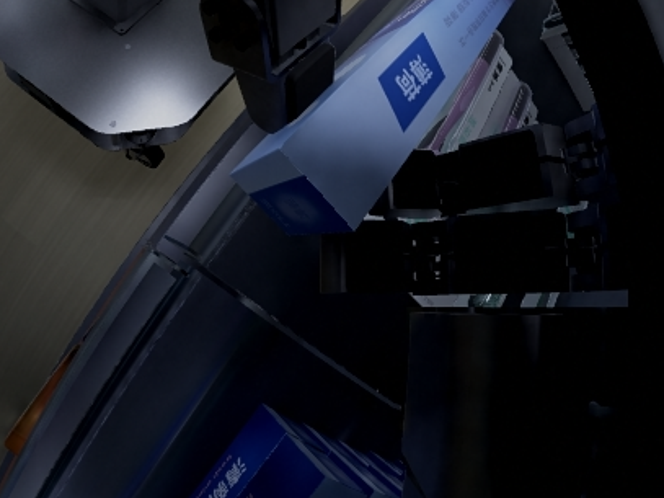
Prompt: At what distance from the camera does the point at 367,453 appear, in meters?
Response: 0.239 m

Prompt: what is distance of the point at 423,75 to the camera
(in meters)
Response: 0.120 m

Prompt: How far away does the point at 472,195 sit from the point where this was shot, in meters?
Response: 0.127 m

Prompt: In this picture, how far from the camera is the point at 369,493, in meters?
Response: 0.150 m

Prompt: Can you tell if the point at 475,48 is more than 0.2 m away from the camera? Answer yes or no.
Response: no

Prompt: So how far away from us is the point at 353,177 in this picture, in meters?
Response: 0.101 m

